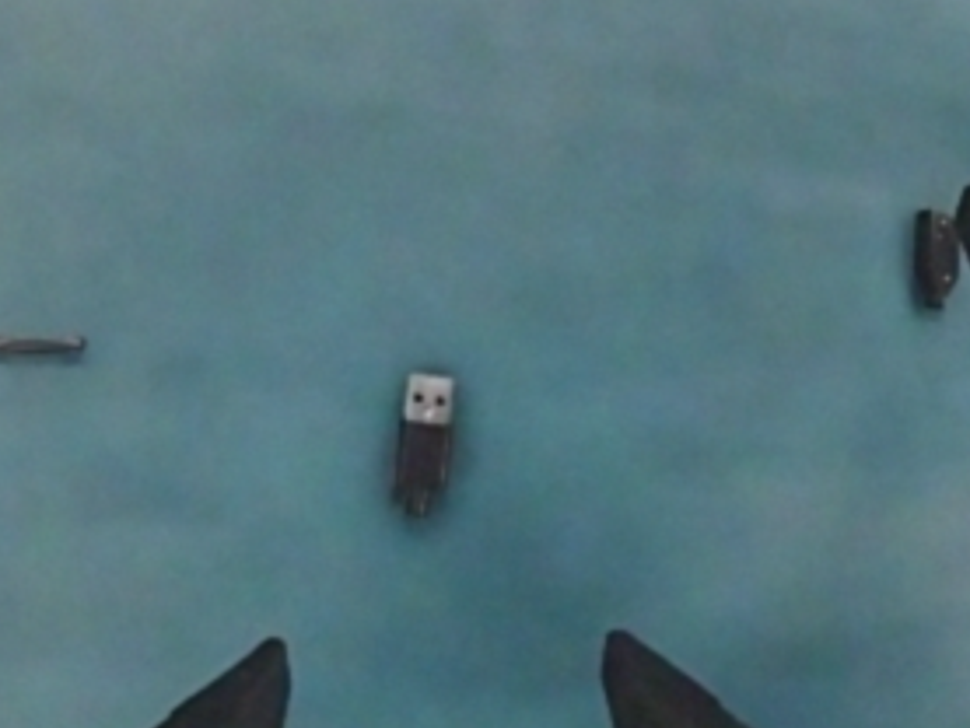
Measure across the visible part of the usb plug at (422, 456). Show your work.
True size ≈ 3.7 cm
Opposite edges: (416, 517), (431, 378)
Size in pixels = √((431 - 416)² + (517 - 378)²) = 140 px
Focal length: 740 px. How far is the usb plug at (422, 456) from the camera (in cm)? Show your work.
Depth = focal length · true size / size in pixels = 740 · 3.7 / 140 = 19.6 cm
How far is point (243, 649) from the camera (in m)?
0.198
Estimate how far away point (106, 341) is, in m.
0.186
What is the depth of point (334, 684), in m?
0.203
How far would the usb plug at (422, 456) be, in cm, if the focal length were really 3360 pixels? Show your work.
Depth = focal length · true size / size in pixels = 3360 · 3.7 / 140 = 88.8 cm
